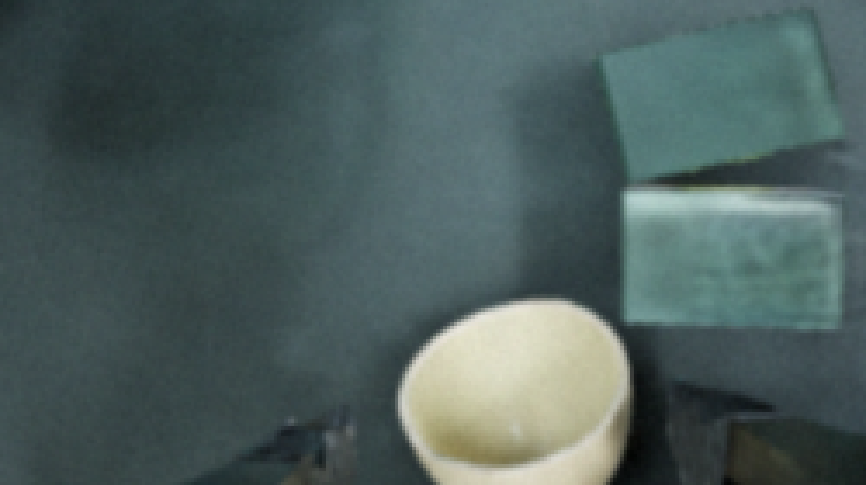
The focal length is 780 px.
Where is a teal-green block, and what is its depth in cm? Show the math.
Position in the image: (677, 275)
Edge pixels: (731, 325), (734, 187)
Size in the image = sqrt((734 - 731)^2 + (325 - 187)^2) = 138 px
True size ≈ 2.2 cm
Distance from the camera = focal length * true size / size in the image = 780 * 2.2 / 138 = 12.4 cm
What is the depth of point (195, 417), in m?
0.196
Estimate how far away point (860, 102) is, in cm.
14.0
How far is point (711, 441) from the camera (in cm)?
12.4
